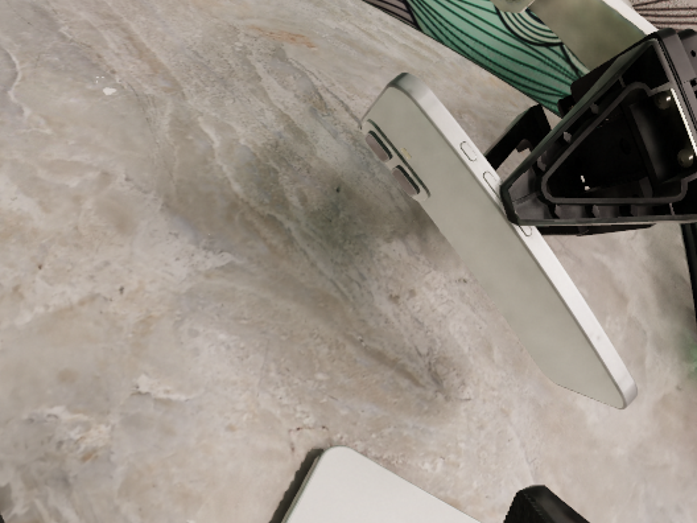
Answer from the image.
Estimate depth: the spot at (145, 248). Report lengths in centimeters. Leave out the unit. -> 27.0
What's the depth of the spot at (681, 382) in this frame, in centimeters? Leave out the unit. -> 38.6
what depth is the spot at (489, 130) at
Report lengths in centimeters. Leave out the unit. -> 48.3
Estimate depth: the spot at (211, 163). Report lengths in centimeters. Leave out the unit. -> 32.5
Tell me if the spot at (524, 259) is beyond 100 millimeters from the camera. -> yes
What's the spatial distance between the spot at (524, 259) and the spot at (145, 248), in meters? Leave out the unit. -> 0.170
